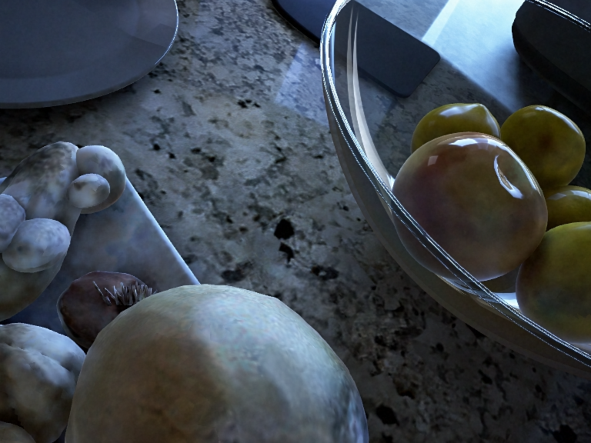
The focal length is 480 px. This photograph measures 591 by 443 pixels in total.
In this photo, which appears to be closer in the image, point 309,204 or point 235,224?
point 235,224

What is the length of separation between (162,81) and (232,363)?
0.25m

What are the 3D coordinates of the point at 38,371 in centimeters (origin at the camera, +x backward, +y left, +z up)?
(-15.4, 8.2, -4.8)

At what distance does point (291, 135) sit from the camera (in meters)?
0.34

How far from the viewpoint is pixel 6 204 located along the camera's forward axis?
186 mm

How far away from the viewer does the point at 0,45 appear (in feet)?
0.95

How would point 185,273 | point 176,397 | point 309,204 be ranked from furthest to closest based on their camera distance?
point 309,204 > point 185,273 > point 176,397

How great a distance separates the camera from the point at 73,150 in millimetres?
213

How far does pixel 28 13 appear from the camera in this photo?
31.3cm

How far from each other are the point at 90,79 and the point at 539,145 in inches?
10.99

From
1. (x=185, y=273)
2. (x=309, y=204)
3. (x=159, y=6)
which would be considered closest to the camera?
(x=185, y=273)

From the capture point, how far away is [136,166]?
0.28 metres

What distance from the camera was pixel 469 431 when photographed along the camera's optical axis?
9.89 inches

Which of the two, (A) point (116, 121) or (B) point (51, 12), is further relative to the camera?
(B) point (51, 12)

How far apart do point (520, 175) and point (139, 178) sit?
0.675 feet

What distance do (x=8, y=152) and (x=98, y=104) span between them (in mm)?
61

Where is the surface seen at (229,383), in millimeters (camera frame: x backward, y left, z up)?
(-122, 17, -41)

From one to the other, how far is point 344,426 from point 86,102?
251mm

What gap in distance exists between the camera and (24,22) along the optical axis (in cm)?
30.8

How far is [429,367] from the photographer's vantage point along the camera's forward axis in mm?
266

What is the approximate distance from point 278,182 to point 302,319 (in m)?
0.16

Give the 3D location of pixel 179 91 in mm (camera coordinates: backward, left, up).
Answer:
(-328, 79, 88)

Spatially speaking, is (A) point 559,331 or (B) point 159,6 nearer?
(A) point 559,331
